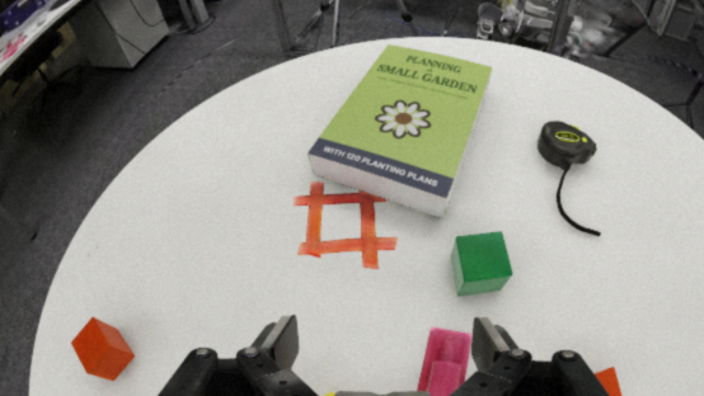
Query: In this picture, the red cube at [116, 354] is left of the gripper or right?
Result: Left
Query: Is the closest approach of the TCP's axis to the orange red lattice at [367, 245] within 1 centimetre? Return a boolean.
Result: False
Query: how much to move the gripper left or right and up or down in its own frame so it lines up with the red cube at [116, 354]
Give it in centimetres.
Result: 30.0 centimetres left, 13.0 centimetres down
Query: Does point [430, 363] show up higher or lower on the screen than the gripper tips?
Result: Lower
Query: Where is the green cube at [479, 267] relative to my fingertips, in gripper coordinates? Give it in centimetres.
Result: 9.0 centimetres right, 1.7 centimetres down, 15.7 centimetres forward
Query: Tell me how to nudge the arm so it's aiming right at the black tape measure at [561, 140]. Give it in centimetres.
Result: 23.3 centimetres right, 11.3 centimetres up
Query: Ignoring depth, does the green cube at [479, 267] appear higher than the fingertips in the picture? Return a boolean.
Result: True
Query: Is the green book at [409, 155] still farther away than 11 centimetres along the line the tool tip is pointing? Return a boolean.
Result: True
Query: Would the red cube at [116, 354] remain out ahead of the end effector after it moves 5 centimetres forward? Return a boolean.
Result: True
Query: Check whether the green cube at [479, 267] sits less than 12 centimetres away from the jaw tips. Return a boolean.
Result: False
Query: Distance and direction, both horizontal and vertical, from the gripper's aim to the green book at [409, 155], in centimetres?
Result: 2.8 centimetres right, 9.2 centimetres up
